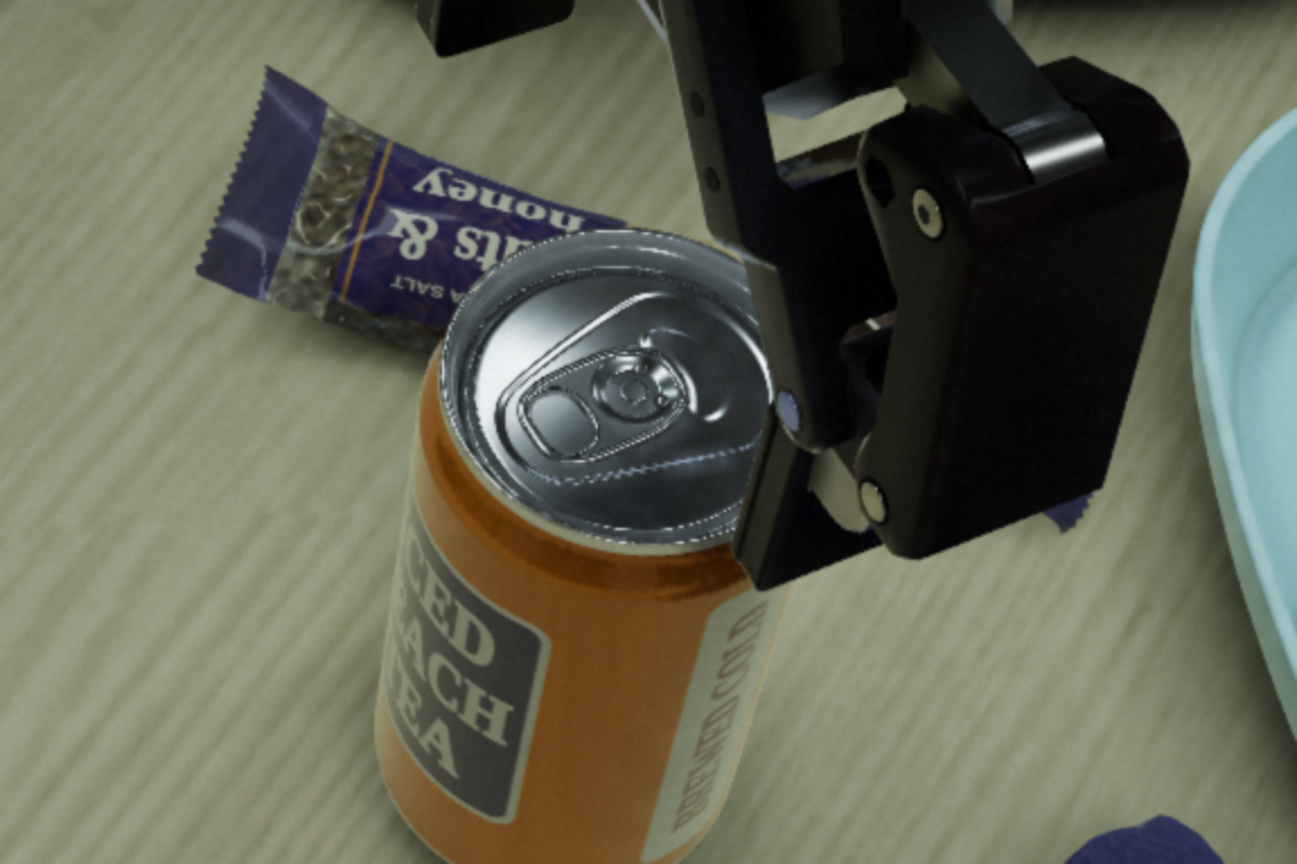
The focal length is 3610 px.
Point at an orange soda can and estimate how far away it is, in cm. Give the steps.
Pixel: (567, 612)
Edge pixels: (399, 535), (791, 591)
Apparent size = sqrt((791 - 399)^2 + (591 - 535)^2) = 396 px
True size: about 5.6 cm
Distance from the camera = focal length * true size / apparent size = 3610 * 5.6 / 396 = 51.1 cm
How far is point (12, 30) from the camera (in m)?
0.643
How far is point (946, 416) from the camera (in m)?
0.386
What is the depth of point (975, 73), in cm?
37.7
